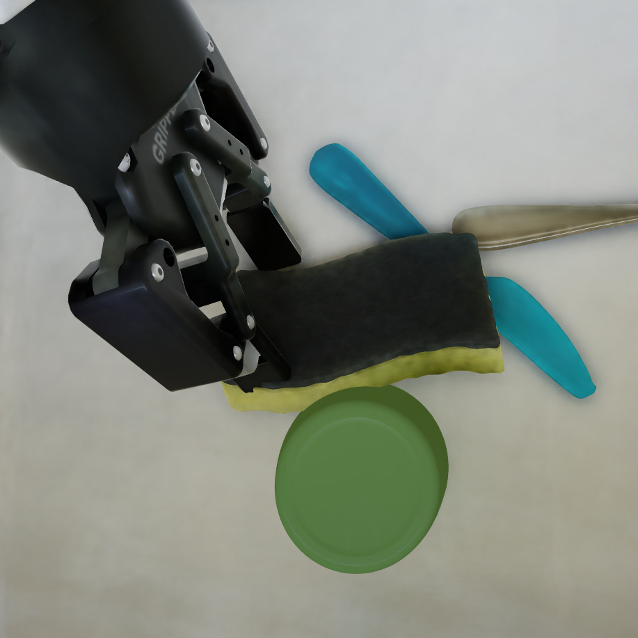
Find the depth of the blue table knife located at <539, 325>. I need it in cm. Return JSON.
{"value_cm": 33.4}

Is the green cup located at <375, 458> further back in the scene than the spot at <42, 367>? Return JSON.
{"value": false}

quick check: the spot at <234, 126> or the spot at <248, 347> closer to cam? Return JSON.
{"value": "spot at <248, 347>"}

Could you work out the distance between the green cup located at <375, 458> and the spot at <451, 251>, in cm? Return JSON.
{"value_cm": 11.3}

